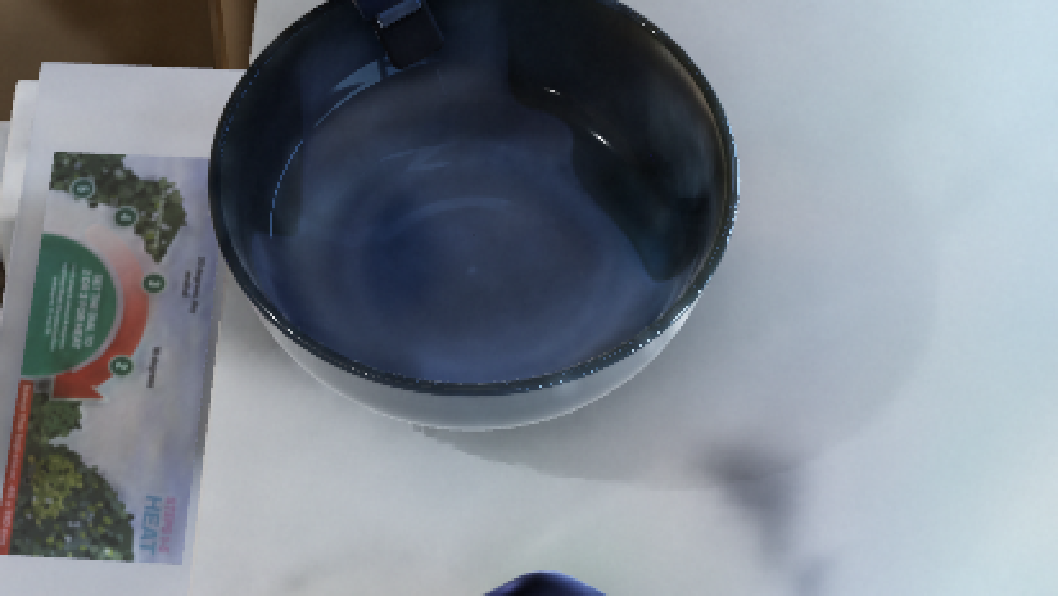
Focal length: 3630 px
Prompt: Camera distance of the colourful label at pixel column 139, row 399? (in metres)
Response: 1.52m

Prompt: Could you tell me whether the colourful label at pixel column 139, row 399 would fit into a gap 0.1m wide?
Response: yep

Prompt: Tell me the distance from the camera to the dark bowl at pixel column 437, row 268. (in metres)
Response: 1.33m

